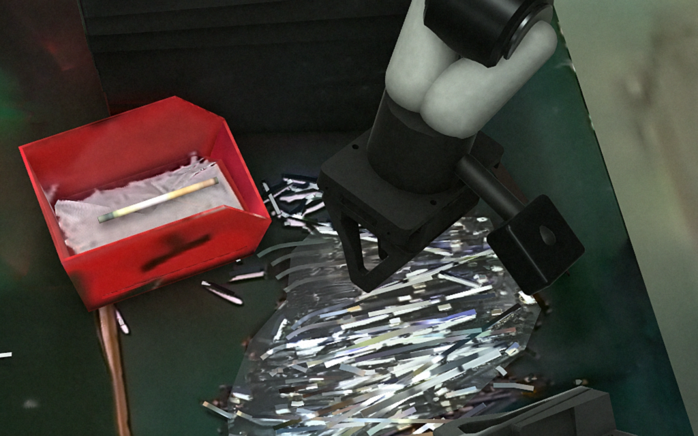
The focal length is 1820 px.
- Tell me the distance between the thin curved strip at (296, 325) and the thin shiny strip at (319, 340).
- About 1.9 cm.
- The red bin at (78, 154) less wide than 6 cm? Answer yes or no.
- no
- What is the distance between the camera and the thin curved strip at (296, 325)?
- Close to 118.7 cm.
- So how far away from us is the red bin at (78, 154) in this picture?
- 122.1 cm from the camera.
